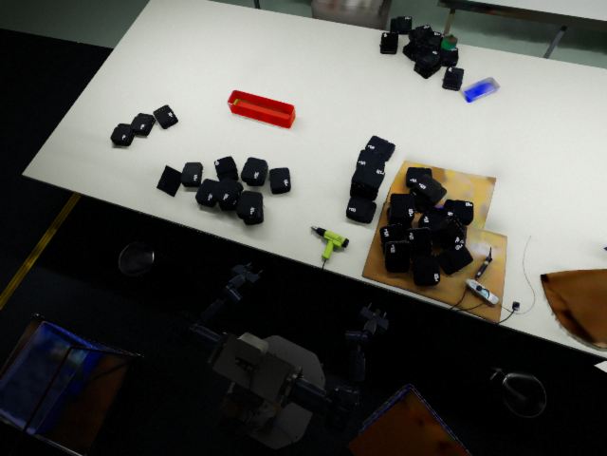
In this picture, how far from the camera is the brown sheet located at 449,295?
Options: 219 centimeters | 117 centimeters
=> 219 centimeters
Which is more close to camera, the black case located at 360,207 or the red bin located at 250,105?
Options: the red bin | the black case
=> the black case
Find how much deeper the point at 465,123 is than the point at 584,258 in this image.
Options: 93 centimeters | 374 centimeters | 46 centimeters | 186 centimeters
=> 46 centimeters
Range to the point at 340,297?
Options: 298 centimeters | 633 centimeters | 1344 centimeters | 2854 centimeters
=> 298 centimeters
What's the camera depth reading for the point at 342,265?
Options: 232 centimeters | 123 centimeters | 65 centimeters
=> 232 centimeters
